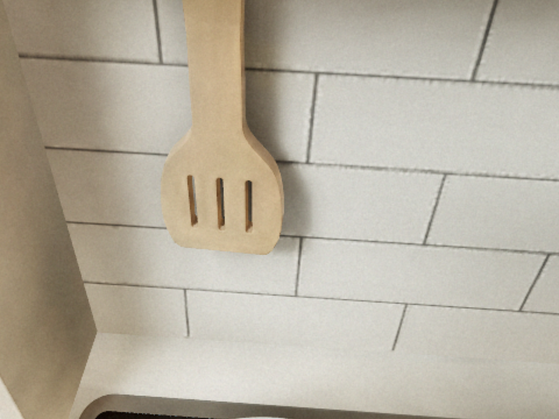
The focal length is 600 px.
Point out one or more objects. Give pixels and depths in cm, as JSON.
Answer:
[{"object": "wooden slotted spatula", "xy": [214, 129], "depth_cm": 18.2}]

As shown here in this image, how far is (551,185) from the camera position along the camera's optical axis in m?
0.217

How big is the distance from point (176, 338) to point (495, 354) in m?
0.154

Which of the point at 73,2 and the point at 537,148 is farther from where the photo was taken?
the point at 537,148

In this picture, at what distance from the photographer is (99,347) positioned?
0.948 feet

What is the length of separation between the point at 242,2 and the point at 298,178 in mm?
80

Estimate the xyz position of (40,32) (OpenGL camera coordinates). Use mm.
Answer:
(-75, 56, -188)

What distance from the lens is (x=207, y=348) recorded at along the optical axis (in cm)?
29.0

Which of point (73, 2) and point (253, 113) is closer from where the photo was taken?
point (73, 2)

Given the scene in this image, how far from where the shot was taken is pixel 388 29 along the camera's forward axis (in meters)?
0.181

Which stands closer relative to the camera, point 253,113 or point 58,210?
point 253,113

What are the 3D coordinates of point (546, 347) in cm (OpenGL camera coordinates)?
(12.5, -6.5, -28.2)

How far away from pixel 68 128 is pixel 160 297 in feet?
0.310

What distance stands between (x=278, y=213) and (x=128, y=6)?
0.264ft

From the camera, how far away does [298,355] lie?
289 millimetres

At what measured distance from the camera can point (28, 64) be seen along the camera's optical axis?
19.6 centimetres

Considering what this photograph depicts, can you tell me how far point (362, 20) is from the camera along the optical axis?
17.9 cm

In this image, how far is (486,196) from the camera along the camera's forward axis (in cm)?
22.2
